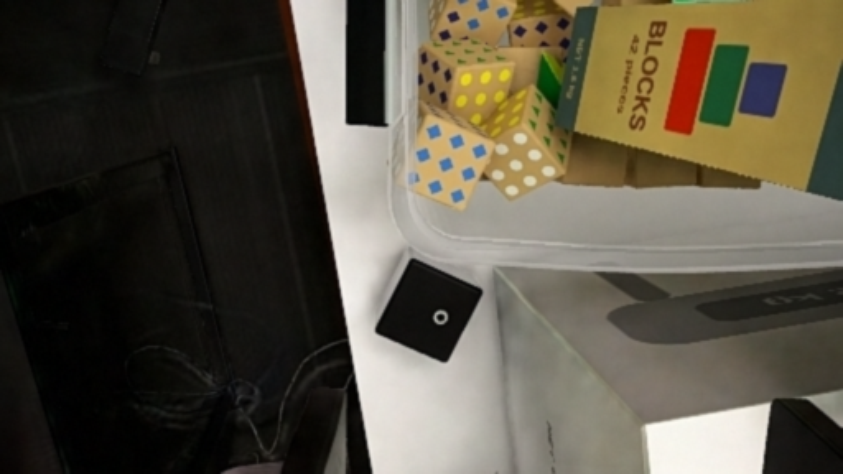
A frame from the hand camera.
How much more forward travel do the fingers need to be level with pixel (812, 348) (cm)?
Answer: 25.4 centimetres
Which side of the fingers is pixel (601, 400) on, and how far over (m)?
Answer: Right: 0.077 metres
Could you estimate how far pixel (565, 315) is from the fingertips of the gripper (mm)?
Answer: 401 millimetres
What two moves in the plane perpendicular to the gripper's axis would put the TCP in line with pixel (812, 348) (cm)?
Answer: Right: 19.8 centimetres, down: 8.4 centimetres
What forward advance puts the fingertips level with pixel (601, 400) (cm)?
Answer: 24.6 centimetres
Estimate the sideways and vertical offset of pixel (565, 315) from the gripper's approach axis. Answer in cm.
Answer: Right: 8.1 centimetres, down: 10.5 centimetres
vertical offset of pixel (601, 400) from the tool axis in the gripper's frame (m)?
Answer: Down: 0.112 metres
